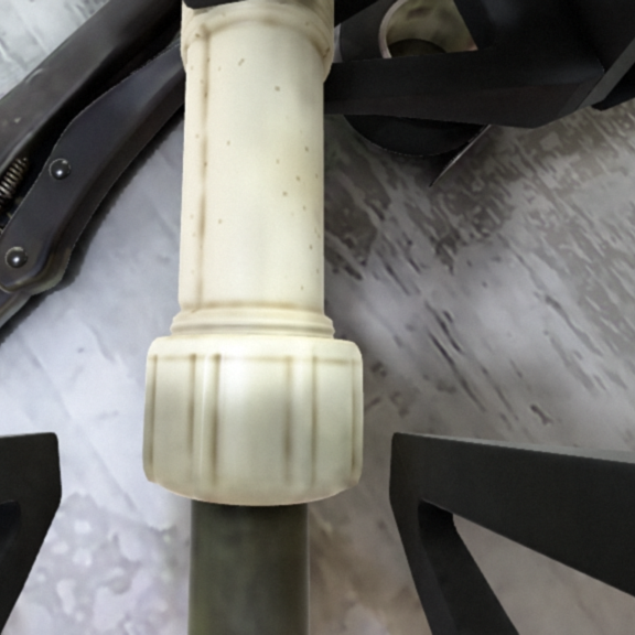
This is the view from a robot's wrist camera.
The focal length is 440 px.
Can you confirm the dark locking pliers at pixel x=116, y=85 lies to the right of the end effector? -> no
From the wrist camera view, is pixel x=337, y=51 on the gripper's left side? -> no
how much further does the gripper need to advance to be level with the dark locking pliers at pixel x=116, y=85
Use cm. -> 7.3 cm
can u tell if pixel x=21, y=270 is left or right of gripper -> left
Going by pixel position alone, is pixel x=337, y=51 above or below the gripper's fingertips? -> above
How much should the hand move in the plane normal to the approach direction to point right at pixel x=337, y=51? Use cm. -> right 3.3 cm, up 10.5 cm
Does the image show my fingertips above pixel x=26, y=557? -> yes
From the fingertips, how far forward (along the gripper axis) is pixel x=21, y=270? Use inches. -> 2.1 in
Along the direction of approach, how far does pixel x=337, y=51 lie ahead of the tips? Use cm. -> 7.5 cm
